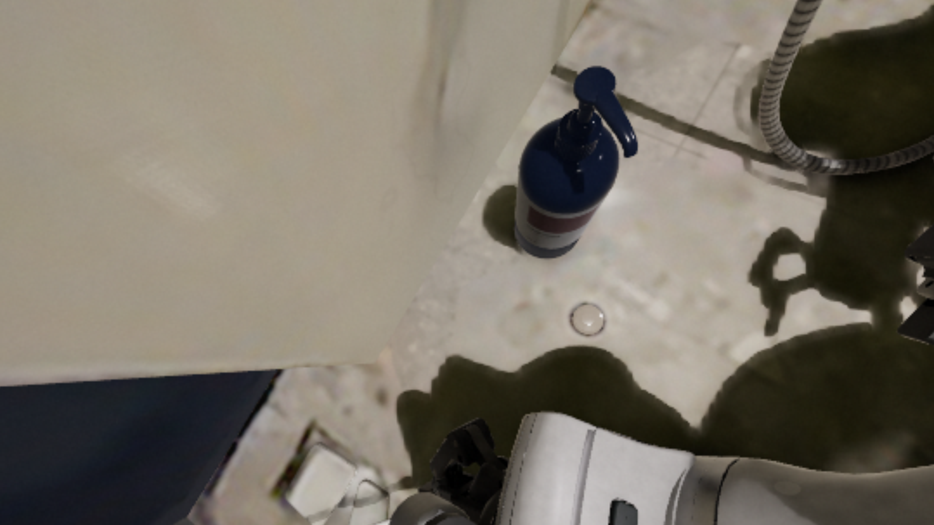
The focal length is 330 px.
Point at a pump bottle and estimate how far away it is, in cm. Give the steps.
Pixel: (557, 187)
Edges: (518, 182), (604, 198)
Apparent size = √((604 - 518)² + (198 - 182)²) = 87 px
Actual size ≈ 6.3 cm
Depth = focal length · actual size / apparent size = 330 · 6.3 / 87 = 23.9 cm
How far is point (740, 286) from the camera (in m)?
0.327
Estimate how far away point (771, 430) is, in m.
0.306
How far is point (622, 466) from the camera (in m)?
0.111
